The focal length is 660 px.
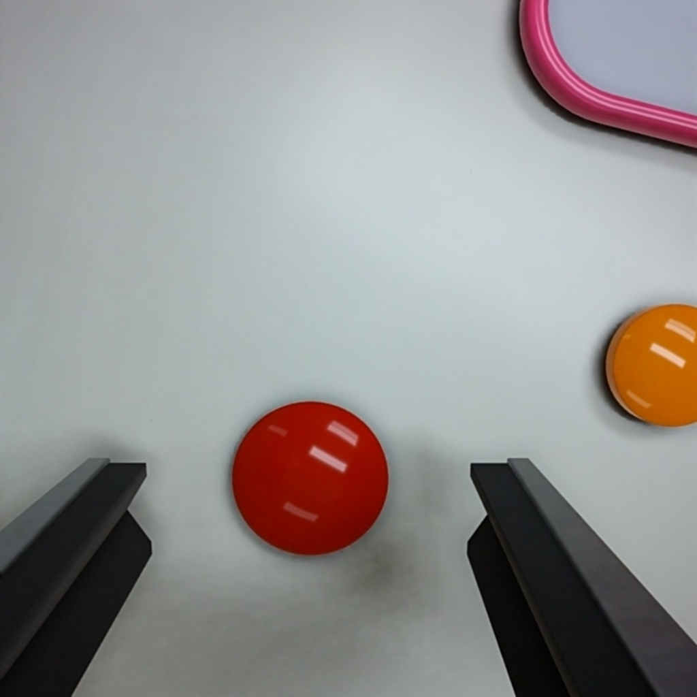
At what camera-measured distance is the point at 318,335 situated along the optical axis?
165 mm

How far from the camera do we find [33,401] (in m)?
0.17

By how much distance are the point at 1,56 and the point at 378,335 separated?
0.375ft

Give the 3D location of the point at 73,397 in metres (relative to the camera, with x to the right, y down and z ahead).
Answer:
(-0.069, 0.012, 0.166)

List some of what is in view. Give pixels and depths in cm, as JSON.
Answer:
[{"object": "red magnet", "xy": [322, 474], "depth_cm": 15.8}]

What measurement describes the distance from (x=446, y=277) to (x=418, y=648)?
9.6 cm

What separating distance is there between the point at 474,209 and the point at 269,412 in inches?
2.81

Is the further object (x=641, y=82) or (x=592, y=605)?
(x=641, y=82)

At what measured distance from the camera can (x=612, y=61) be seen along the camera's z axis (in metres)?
0.15

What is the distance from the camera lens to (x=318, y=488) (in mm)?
158

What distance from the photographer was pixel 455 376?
16.6 cm

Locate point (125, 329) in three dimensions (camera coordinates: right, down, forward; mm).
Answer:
(-56, -5, 165)

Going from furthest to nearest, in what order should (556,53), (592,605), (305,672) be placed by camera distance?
(305,672) > (556,53) > (592,605)

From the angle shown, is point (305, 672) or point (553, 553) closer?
point (553, 553)

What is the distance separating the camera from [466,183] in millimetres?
163

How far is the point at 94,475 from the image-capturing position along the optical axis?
0.12 metres

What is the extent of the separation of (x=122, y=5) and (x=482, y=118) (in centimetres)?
9.1

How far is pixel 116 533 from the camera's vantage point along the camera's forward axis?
0.13 metres
